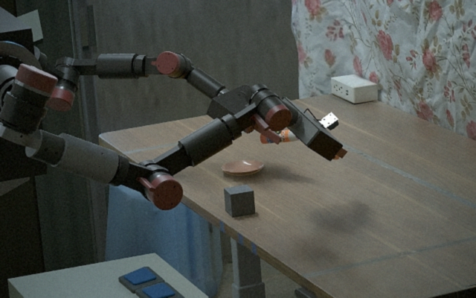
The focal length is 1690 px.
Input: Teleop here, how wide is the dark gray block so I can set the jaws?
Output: 0.07 m.
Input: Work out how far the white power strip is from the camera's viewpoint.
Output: 4.42 m.
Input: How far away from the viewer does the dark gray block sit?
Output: 3.58 m.
